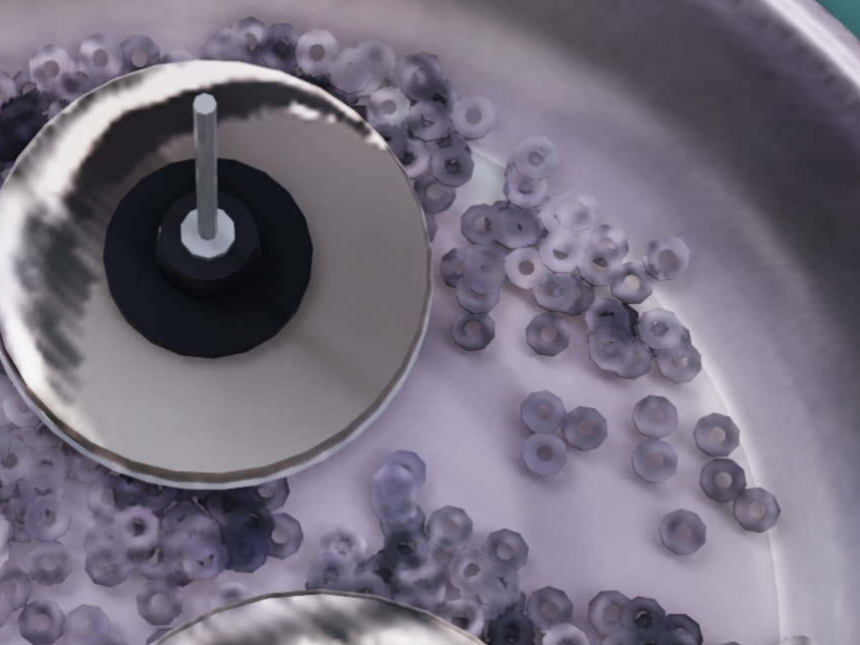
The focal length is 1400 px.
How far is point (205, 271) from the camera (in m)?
0.115
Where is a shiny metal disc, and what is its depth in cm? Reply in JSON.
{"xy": [132, 306], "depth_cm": 11.8}
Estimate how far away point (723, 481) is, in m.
0.123
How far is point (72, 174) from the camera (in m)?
0.123
